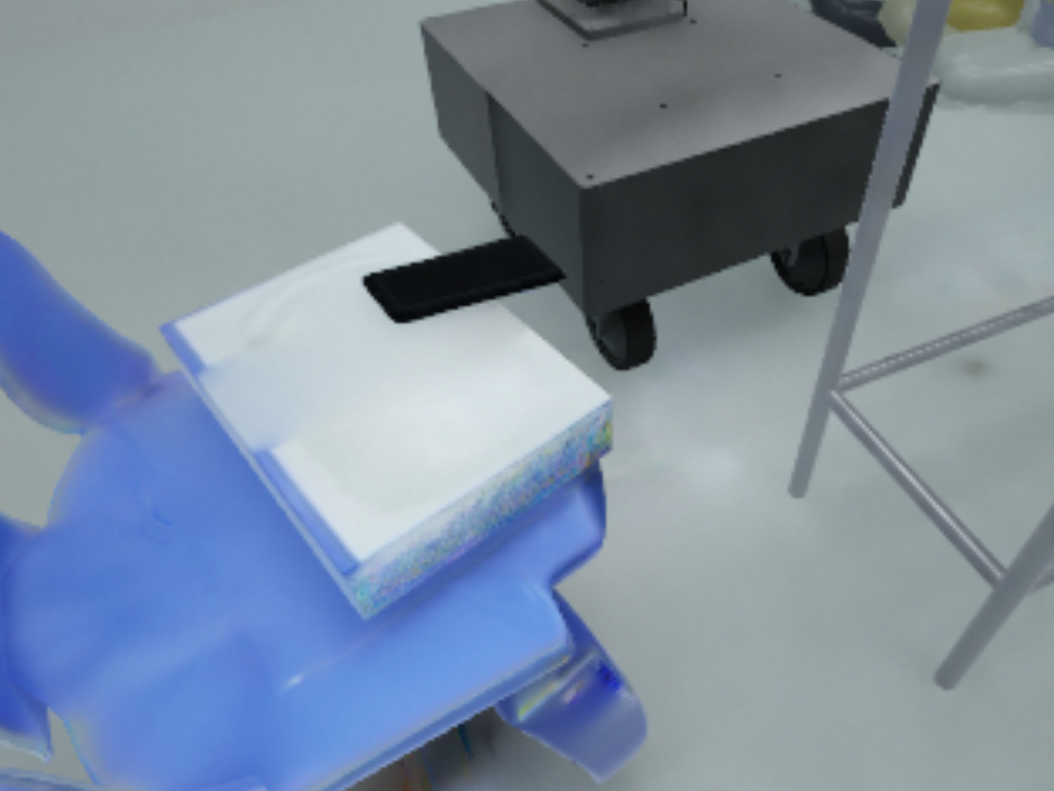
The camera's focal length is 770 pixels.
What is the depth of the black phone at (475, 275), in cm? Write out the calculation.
Real span ≈ 14.0 cm
Edges: (374, 302), (548, 256)
Span in pixels = sqrt((548 - 374)^2 + (302 - 256)^2) = 180 px
Depth = focal length * real span / span in pixels = 770 * 14.0 / 180 = 59.9 cm
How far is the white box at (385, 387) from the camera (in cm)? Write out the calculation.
Real span ≈ 20.9 cm
Edges: (260, 477), (501, 306)
Span in pixels = sqrt((501 - 260)^2 + (477 - 306)^2) = 296 px
Depth = focal length * real span / span in pixels = 770 * 20.9 / 296 = 54.4 cm
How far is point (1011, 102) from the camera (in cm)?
177.3
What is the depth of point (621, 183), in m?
0.879
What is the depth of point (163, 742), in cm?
43.6
